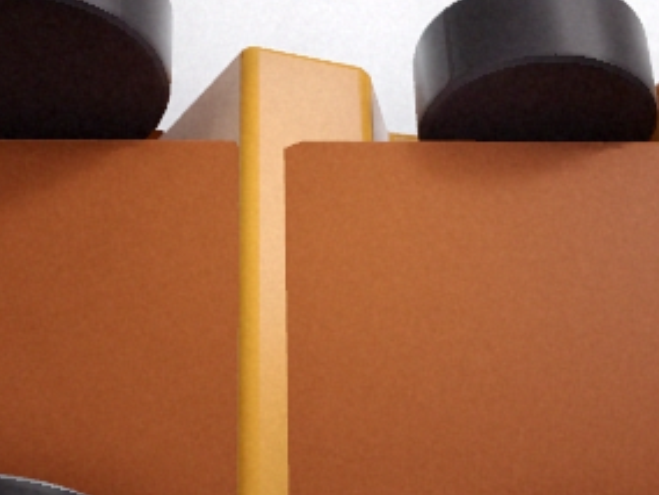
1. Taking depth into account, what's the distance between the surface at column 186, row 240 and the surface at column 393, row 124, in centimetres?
3.8 cm
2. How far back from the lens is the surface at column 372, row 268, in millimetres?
66 mm
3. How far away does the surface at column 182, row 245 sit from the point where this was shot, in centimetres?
6.6 cm
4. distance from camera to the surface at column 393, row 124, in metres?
0.102 m
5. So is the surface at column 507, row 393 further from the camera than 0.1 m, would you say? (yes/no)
No
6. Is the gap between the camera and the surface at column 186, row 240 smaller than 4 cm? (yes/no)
No
